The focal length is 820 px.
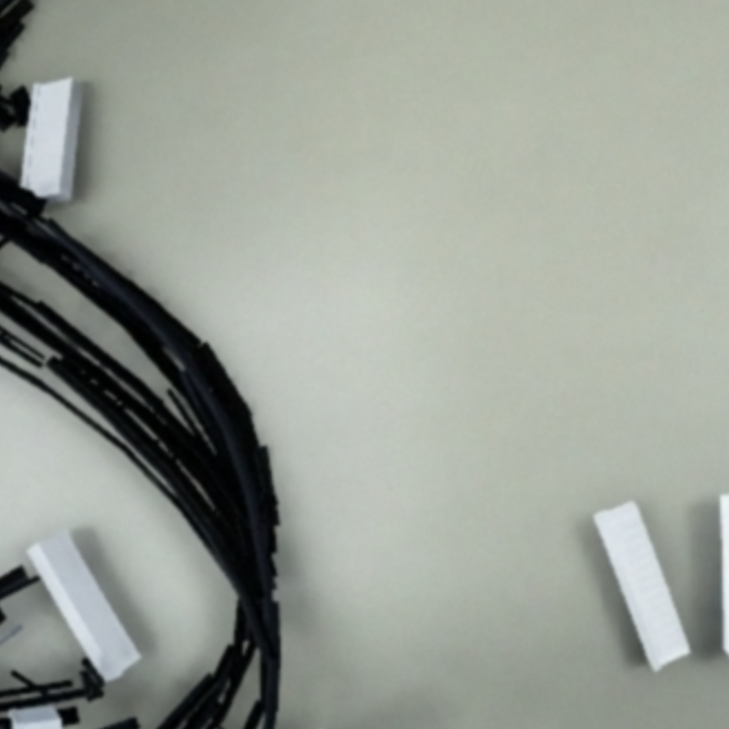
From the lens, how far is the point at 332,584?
0.480ft

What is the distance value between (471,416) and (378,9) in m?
0.078

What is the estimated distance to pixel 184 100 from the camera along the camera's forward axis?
150 millimetres

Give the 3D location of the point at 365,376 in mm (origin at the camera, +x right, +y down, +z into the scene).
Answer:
(0, 2, 146)

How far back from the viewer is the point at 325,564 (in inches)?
5.77

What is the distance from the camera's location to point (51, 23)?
15.4 cm

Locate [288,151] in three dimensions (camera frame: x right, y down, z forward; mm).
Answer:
(-14, -39, 148)

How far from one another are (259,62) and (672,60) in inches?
3.03

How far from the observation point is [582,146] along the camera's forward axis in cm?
14.1

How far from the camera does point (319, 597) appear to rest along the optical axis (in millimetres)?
147

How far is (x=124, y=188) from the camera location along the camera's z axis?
5.97 inches

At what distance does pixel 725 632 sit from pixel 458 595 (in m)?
0.051

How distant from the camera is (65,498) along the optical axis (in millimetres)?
153

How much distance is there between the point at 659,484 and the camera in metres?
0.139

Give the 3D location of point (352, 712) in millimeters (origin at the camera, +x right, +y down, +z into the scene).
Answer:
(-3, 66, 146)
